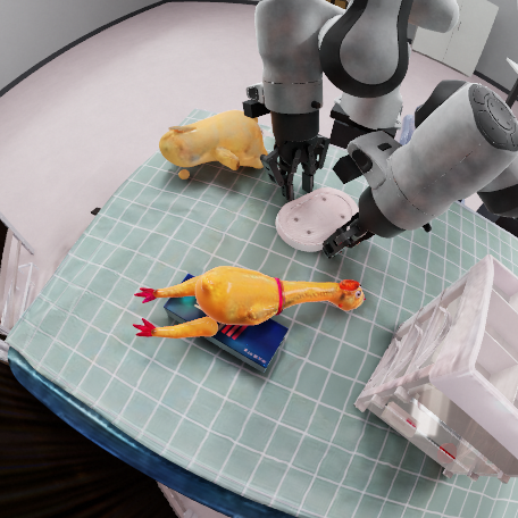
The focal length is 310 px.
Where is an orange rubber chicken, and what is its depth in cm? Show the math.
Position in the image: (218, 291)
Endpoints: (241, 268), (251, 324)
Size in the image = sqrt((251 - 241)^2 + (324 - 268)^2) = 57 px
Actual size: about 7.1 cm
Distance = focal length * actual size / size in the image = 310 * 7.1 / 57 = 38.6 cm
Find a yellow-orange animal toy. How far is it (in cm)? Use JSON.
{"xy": [235, 141], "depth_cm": 49.3}
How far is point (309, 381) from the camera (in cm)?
40.1
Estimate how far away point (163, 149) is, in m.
0.506
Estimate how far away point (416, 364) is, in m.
0.274
